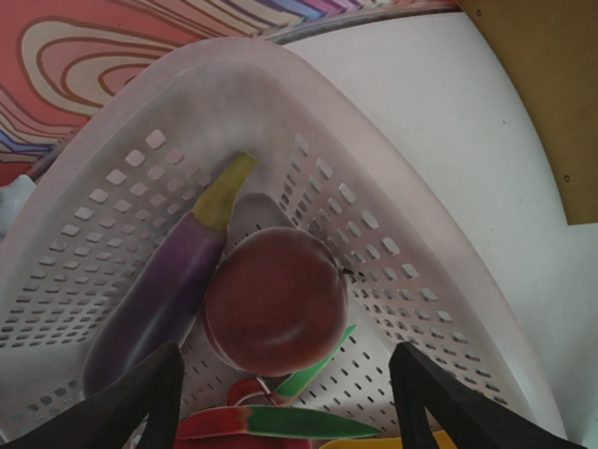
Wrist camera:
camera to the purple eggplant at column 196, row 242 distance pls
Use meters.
0.12 meters or so.
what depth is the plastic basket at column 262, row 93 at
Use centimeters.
8 centimeters from the camera.
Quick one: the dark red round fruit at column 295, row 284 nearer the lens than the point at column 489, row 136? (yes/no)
yes
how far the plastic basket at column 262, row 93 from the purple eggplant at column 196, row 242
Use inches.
I get 3 inches.
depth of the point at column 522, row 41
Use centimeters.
I'd estimate 14 centimeters.
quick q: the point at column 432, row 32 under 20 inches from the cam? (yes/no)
yes
